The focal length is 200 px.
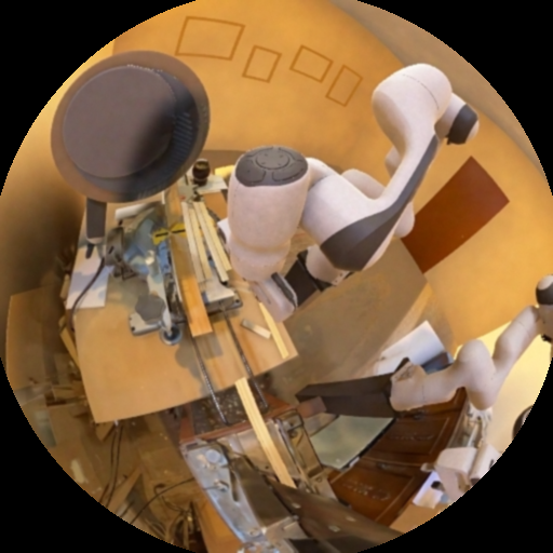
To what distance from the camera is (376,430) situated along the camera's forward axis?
748 mm

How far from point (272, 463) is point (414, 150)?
0.560 m

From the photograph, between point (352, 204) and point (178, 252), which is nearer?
point (352, 204)

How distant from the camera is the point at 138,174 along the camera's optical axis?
0.304 meters

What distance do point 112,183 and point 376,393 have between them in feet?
3.313

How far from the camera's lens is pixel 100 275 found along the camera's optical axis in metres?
0.457

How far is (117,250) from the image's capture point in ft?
1.396

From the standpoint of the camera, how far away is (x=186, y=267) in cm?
47.4

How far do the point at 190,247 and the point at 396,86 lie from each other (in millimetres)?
574

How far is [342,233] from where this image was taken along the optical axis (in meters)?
0.207

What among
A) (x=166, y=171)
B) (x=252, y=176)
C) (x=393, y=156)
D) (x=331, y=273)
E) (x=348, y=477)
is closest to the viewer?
(x=252, y=176)

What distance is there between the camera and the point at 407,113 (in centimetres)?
15.9

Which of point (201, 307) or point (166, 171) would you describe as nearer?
point (166, 171)

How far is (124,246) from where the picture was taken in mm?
455

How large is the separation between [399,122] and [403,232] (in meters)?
0.349

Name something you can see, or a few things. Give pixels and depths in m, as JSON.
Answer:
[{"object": "dark grey round machine", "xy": [150, 95], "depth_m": 0.178}, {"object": "pale wood molding", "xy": [252, 403], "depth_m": 0.319}, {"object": "white card", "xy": [84, 274], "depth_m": 0.433}]

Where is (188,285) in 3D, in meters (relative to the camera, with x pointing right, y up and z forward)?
(-0.215, -0.022, 0.453)

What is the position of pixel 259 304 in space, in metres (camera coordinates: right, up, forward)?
(-0.051, -0.084, 0.596)
